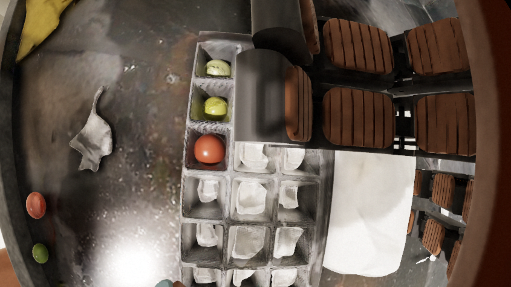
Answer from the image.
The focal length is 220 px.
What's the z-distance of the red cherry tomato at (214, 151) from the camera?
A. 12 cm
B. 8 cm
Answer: A. 12 cm
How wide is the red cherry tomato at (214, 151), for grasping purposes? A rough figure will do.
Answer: 2 cm.
